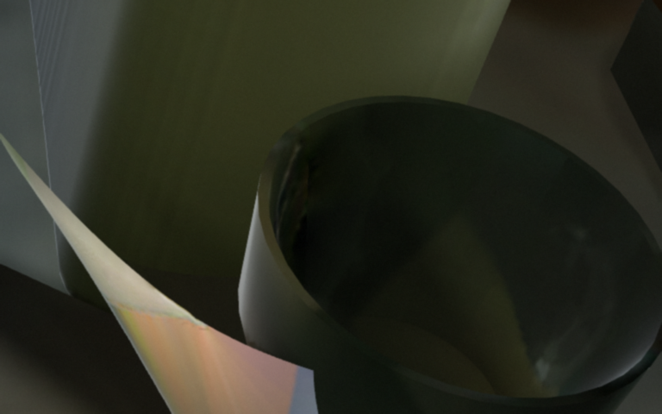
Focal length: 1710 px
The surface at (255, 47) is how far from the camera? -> 26.2 in
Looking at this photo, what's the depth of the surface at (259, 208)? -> 24.1 in
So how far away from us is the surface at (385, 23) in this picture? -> 26.3 in
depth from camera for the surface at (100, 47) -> 28.5 in
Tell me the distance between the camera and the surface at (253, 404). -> 24.4 in
